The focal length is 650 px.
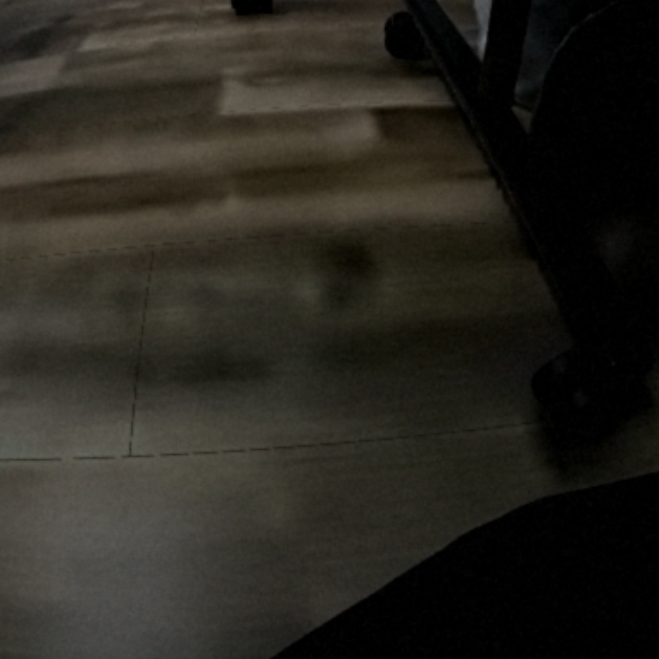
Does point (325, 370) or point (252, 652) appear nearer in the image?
point (252, 652)

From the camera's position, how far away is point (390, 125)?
0.643m

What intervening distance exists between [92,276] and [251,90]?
0.300m

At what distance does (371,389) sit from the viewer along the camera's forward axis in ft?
1.475

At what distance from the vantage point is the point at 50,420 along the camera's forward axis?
437 mm

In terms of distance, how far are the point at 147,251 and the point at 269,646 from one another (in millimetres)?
336

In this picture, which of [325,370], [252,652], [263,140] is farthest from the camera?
[263,140]

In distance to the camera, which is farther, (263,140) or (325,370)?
(263,140)

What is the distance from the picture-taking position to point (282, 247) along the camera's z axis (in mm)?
536

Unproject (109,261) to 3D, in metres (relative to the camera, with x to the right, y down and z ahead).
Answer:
(-0.187, -0.057, 0.532)

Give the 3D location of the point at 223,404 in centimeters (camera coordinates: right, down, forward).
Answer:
(-7.3, 5.2, 44.4)

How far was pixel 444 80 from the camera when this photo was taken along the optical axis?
70.0 cm

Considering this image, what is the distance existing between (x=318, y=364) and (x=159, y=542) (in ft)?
0.546

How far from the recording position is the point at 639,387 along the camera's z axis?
442 millimetres

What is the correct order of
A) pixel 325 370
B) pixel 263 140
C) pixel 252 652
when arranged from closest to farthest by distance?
pixel 252 652
pixel 325 370
pixel 263 140

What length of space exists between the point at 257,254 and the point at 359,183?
12.4 cm

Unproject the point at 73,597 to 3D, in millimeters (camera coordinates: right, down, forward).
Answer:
(-159, 165, 359)

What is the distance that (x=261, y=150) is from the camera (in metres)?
0.619

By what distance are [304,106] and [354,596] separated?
1.643 feet

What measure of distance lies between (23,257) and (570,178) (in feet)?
1.580

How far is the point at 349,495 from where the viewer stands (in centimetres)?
40.1

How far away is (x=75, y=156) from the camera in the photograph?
2.058ft

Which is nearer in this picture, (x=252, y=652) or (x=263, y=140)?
(x=252, y=652)
